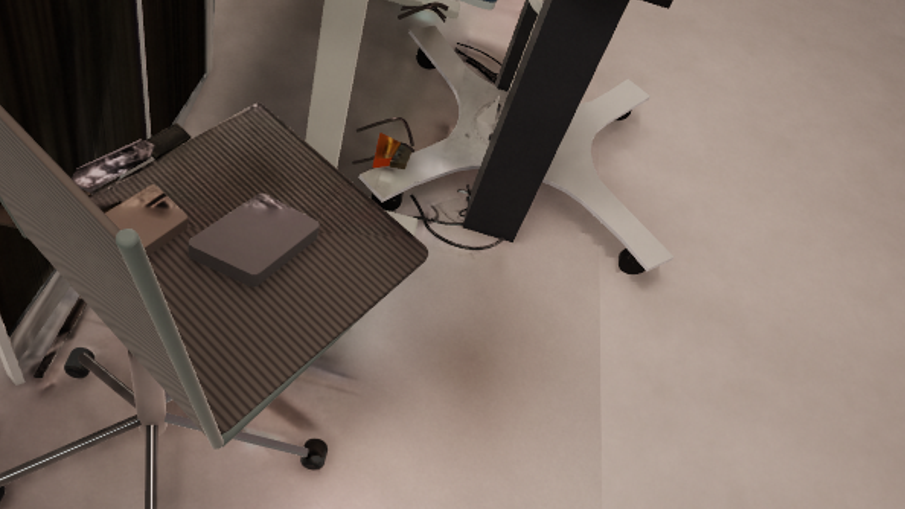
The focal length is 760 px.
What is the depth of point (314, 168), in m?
1.381
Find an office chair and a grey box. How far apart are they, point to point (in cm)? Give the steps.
Office chair: pixel (195, 349), depth ≈ 111.1 cm
Grey box: pixel (285, 229), depth ≈ 123.9 cm
Gap across the image ≈ 22.2 cm
Depth gap = 123.9 - 111.1 = 12.8 cm
Total distance = sqrt(gap across the image^2 + depth gap^2) = sqrt(22.2^2 + 12.8^2) = 25.6 cm
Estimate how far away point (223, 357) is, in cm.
111.3
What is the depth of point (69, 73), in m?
1.331
